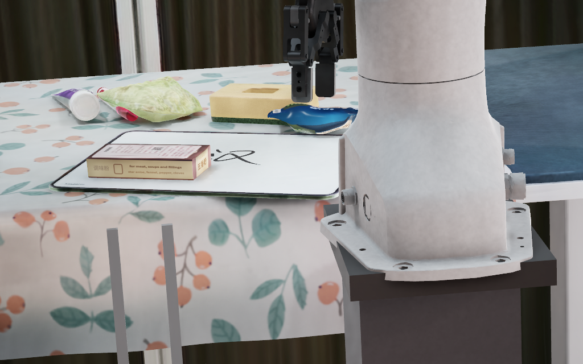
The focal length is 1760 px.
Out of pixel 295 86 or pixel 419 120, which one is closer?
pixel 419 120

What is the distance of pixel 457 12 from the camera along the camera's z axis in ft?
4.81

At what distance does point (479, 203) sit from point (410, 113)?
102mm

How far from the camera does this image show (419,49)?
146.8 centimetres

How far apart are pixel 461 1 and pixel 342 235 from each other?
0.738ft

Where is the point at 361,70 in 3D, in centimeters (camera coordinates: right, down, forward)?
(6.0, -9.5, 151.1)

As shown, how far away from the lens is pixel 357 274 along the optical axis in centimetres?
142.6

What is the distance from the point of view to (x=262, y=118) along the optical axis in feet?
6.57

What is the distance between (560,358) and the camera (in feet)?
7.11

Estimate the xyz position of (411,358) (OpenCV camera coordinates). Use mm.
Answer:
(104, 153, 1526)

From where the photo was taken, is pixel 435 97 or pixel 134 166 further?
pixel 134 166

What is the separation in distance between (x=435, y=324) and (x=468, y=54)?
0.769 ft

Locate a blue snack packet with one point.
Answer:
(337,116)

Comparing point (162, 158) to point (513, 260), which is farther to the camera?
point (162, 158)

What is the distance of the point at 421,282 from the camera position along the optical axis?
1430mm

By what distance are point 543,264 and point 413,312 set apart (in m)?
0.14

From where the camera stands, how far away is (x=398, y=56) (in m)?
1.47

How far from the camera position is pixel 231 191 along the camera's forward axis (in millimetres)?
1733
